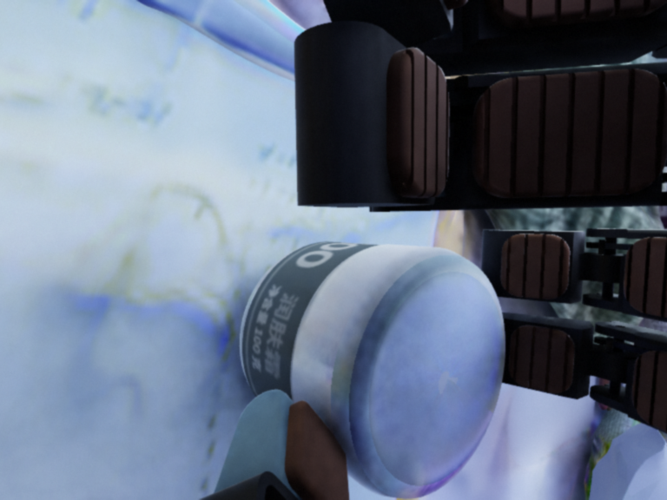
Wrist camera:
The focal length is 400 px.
How far away from the viewer does the short white cylindrical container at (x=278, y=332) sit, in cm?
Answer: 10cm
Where along the depth axis is the spot at (x=280, y=403), counting from the camera, in cm?
Answer: 8cm
Please determine whether the spot at (x=395, y=259) is closer to the camera than the spot at (x=159, y=430). True or false?
Answer: true
Report the depth value at the spot at (x=156, y=253). Answer in cm.
Answer: 12cm
How far off is the spot at (x=280, y=403) from the spot at (x=159, y=430), in cm?
Answer: 6cm
How far does the spot at (x=11, y=5) lie from the point of view of this shot, in cm?
Answer: 9cm
